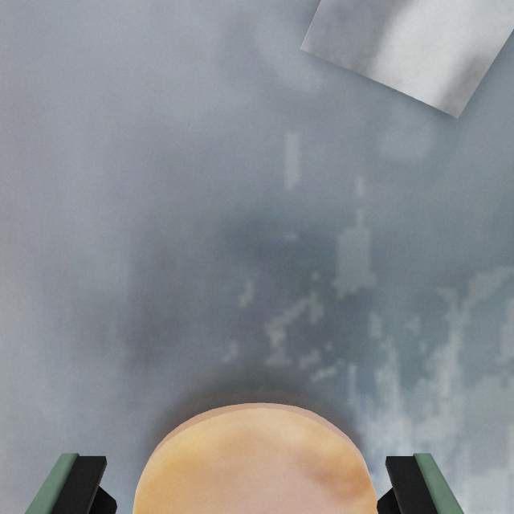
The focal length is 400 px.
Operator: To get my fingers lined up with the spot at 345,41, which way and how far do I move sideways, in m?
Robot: 0.022 to the right
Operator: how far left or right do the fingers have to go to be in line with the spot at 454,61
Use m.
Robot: 0.046 to the right
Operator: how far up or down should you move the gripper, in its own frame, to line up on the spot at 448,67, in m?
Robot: 0.104 up
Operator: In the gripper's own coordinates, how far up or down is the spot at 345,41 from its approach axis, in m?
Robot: 0.109 up
